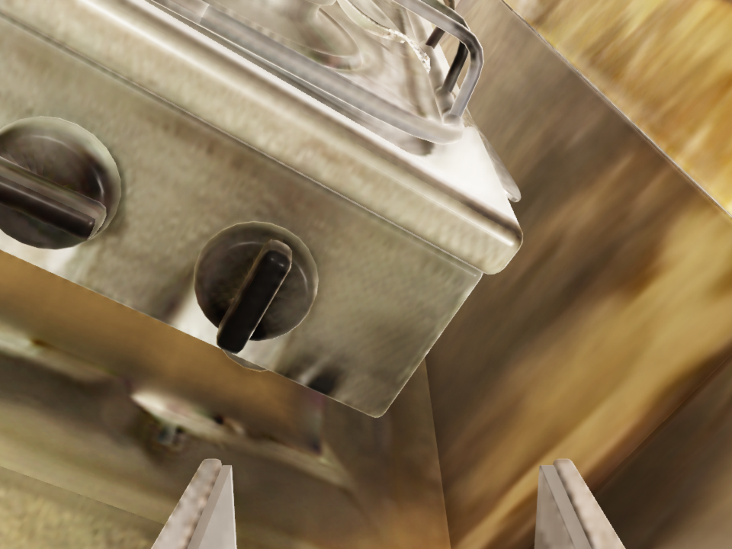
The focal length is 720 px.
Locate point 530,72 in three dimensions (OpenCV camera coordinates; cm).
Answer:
(10.1, -12.4, 44.0)

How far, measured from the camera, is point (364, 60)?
1.090ft

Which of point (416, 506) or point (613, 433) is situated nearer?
point (613, 433)

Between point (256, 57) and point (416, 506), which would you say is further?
point (416, 506)

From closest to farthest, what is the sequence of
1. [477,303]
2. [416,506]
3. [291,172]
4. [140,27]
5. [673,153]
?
1. [140,27]
2. [291,172]
3. [673,153]
4. [416,506]
5. [477,303]

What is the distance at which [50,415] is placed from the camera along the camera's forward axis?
0.23 meters

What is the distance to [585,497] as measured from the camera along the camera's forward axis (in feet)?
0.46

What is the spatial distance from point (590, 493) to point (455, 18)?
20.4cm

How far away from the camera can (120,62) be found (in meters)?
0.20

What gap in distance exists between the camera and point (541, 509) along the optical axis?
0.15 m

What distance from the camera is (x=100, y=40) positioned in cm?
19.6

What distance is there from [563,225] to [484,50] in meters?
0.28

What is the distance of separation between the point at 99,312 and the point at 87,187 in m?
0.09

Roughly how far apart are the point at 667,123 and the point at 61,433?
24.4cm

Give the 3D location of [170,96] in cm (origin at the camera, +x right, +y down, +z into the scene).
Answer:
(-5.5, -5.0, 20.4)

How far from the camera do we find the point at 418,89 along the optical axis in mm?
340

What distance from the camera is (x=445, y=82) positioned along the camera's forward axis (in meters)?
0.30

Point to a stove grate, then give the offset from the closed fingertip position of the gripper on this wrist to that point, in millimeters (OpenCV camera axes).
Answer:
(447, 12), offset (28, -158, 124)
